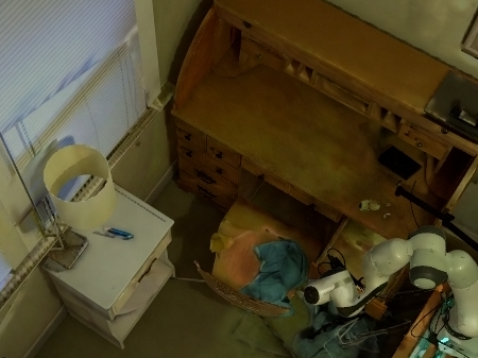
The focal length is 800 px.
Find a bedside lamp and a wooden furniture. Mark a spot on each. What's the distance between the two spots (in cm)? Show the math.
Bedside lamp: pixel (70, 211), depth ≈ 279.0 cm
Wooden furniture: pixel (229, 154), depth ≈ 352.5 cm
Offset across the image ≈ 62.8 cm
Depth offset = 352.5 − 279.0 = 73.5 cm
Straight-line distance = √(offset across the image² + depth offset²) = √(62.8² + 73.5²) = 96.7 cm
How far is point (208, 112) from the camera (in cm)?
351.1
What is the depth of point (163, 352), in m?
3.86
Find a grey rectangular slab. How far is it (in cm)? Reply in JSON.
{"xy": [457, 90], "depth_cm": 305.7}
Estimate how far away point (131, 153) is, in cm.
358.2
